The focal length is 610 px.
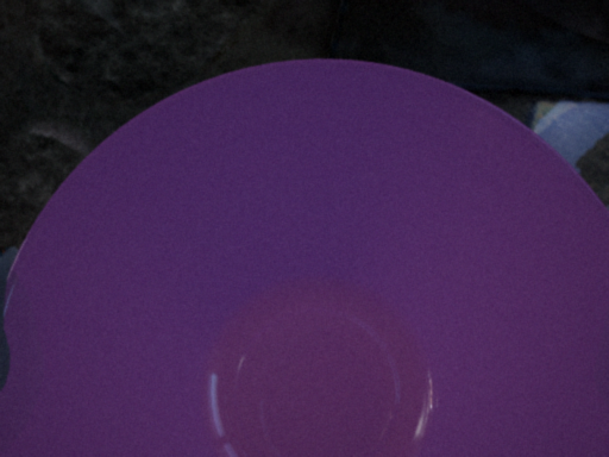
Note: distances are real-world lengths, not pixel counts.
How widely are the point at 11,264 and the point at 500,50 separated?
0.296 metres

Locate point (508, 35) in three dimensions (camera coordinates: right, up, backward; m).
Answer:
(0.105, 0.100, -0.318)

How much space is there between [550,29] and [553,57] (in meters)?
0.015

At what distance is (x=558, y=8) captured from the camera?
30.2cm

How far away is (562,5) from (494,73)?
0.043 metres

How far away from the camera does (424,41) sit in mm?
320

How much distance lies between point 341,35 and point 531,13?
0.097 meters

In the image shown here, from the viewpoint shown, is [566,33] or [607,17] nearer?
[607,17]

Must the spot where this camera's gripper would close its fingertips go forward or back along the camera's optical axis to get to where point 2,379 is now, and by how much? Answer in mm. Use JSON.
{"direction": "back", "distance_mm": 18}

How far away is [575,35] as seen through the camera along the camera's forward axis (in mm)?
312

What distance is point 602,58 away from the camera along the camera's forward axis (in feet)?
1.025

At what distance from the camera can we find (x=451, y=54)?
0.318 metres

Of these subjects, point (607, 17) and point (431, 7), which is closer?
point (607, 17)

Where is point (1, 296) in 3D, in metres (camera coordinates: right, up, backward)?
(-0.034, -0.008, -0.070)

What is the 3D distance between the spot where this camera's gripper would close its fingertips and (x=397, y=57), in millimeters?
252

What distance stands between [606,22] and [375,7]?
0.113 metres

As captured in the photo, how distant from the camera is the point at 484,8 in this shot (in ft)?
1.046

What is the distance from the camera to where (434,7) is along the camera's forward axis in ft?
1.057

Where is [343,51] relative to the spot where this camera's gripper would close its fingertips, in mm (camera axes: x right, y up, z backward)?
(18, 99, -231)

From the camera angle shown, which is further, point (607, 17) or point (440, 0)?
point (440, 0)

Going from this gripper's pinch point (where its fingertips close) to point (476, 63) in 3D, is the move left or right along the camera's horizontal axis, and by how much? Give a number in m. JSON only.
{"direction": "right", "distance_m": 0.086}

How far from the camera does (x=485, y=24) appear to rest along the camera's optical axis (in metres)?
0.319

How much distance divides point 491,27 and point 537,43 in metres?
0.024

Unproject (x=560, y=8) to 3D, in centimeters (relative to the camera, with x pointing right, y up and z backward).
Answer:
(12.5, 10.7, -30.1)

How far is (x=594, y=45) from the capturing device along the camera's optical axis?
1.023 feet
